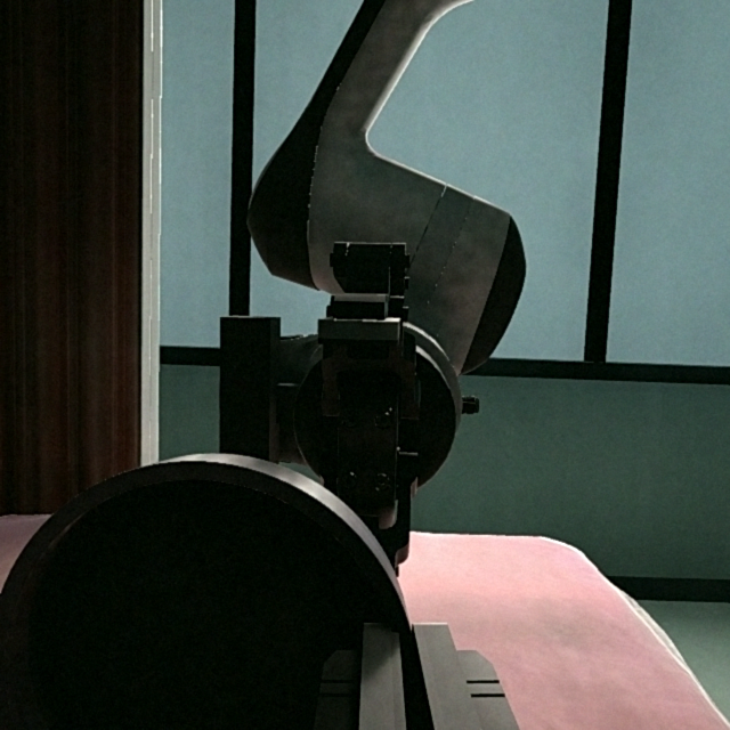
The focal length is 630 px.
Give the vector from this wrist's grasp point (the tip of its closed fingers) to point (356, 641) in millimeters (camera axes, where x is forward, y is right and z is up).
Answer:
(11, -10, 4)

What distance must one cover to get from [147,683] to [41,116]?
89.3 cm

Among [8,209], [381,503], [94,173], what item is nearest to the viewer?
[381,503]

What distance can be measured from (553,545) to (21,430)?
706 mm

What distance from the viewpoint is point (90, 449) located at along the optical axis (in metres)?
0.915

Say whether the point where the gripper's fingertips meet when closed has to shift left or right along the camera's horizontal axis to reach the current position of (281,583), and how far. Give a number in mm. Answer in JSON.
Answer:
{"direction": "left", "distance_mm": 25}

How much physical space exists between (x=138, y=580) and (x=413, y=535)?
662mm

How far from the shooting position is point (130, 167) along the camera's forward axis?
36.10 inches

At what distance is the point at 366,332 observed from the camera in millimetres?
166

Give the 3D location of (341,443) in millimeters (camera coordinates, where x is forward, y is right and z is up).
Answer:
(232, -9, -29)

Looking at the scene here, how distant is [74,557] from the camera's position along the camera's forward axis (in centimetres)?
13.2

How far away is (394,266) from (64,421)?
2.661 feet

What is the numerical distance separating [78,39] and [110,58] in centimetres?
4.5

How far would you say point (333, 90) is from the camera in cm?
36.6

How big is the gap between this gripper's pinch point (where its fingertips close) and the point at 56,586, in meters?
0.075

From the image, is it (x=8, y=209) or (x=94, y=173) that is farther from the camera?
(x=94, y=173)

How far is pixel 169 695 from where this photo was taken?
0.430 ft

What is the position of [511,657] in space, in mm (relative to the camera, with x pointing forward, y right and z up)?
(504, 117, -234)

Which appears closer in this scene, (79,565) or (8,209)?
(79,565)

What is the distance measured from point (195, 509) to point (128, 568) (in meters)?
0.019

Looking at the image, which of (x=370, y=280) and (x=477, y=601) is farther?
(x=477, y=601)

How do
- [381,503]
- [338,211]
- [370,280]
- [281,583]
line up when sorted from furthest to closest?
[338,211]
[381,503]
[370,280]
[281,583]

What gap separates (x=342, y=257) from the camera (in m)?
0.210

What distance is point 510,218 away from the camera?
15.46 inches

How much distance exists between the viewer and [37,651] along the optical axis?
5.22 inches

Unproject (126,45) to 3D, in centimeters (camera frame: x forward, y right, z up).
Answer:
(89.7, -34.0, 45.6)

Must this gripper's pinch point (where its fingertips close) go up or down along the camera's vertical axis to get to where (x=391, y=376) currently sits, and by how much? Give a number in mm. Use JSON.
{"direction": "up", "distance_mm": 56}
